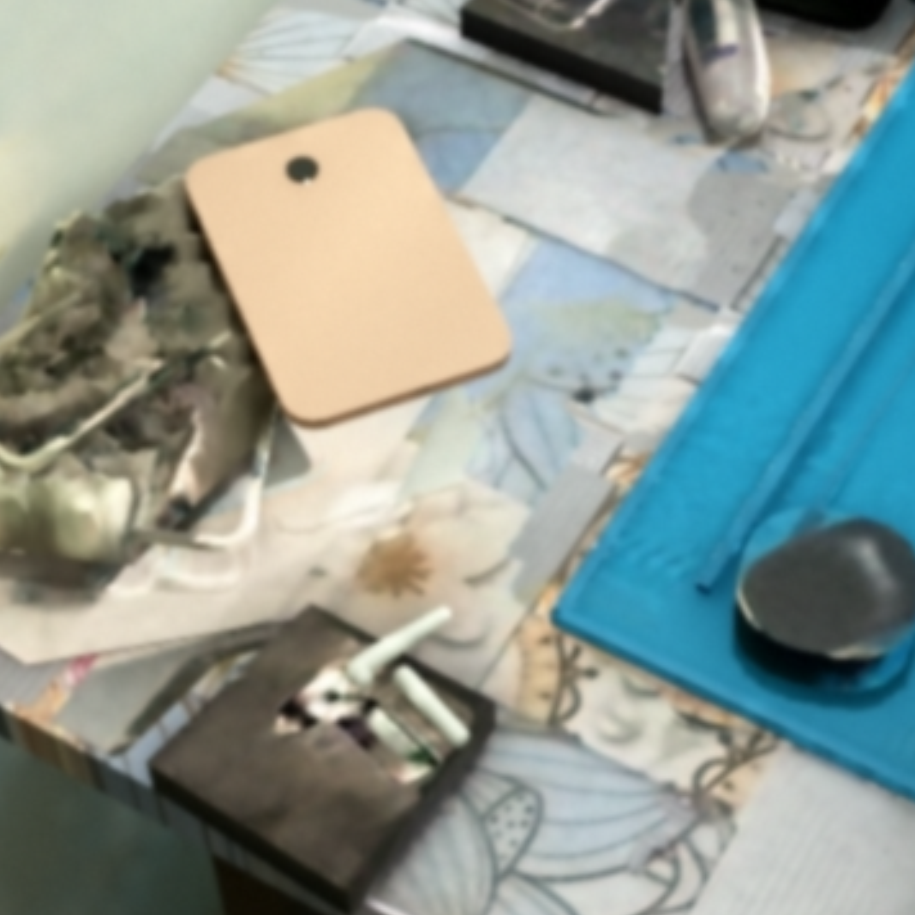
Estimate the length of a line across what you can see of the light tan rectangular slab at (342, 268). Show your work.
True size ≈ 9.7 cm
Endpoints: (239, 314), (452, 220)
Apparent size = √((452 - 239)² + (314 - 220)²) = 233 px
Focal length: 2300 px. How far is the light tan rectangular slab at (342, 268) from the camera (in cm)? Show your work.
Depth = focal length · true size / apparent size = 2300 · 9.7 / 233 = 95.8 cm
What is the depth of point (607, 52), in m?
1.045
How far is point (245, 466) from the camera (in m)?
0.938
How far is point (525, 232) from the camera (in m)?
1.005
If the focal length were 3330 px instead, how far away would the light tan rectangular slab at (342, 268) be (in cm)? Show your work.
Depth = focal length · true size / apparent size = 3330 · 9.7 / 233 = 138.6 cm
